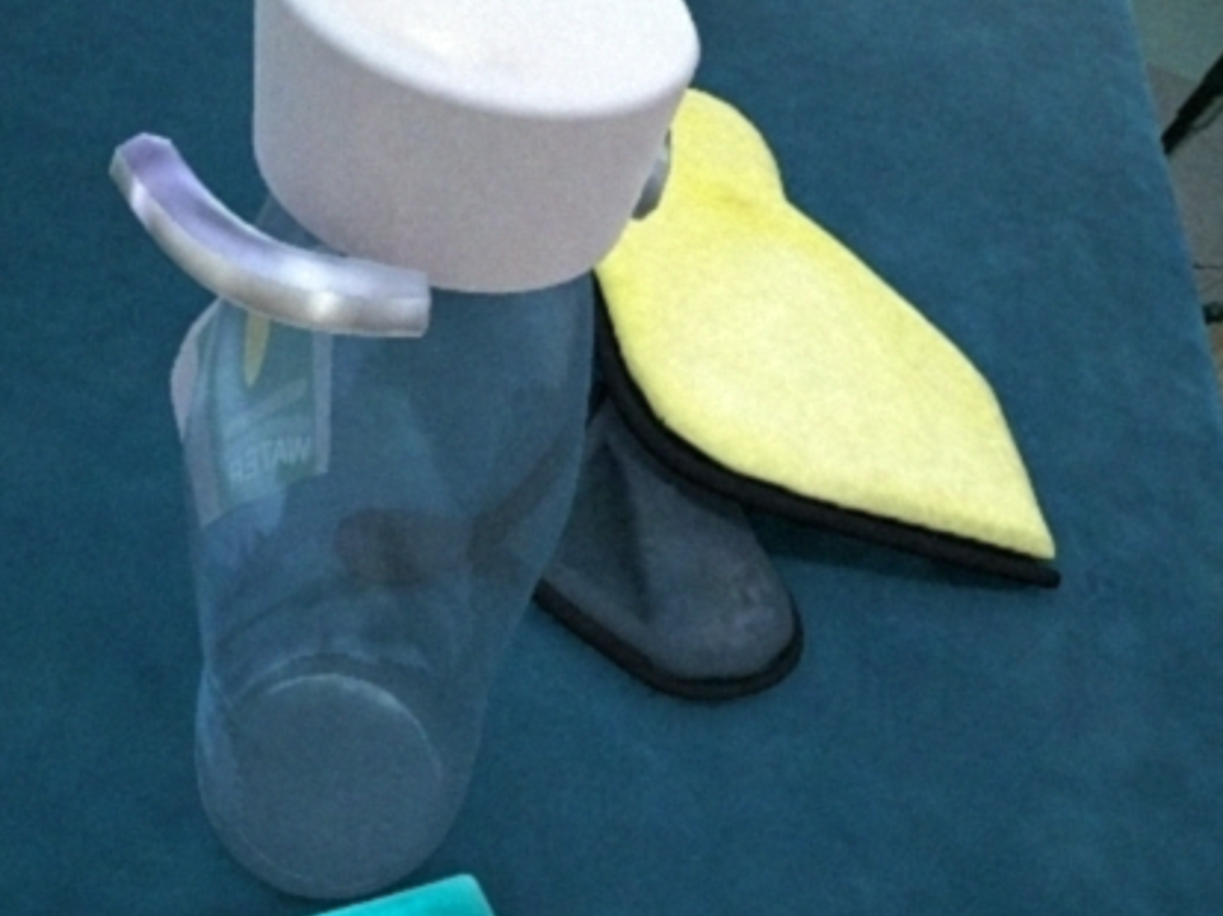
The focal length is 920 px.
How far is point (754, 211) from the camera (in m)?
0.33
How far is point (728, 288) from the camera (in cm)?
28.1
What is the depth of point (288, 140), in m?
0.07
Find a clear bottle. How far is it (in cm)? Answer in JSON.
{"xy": [435, 465], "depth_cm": 8.4}
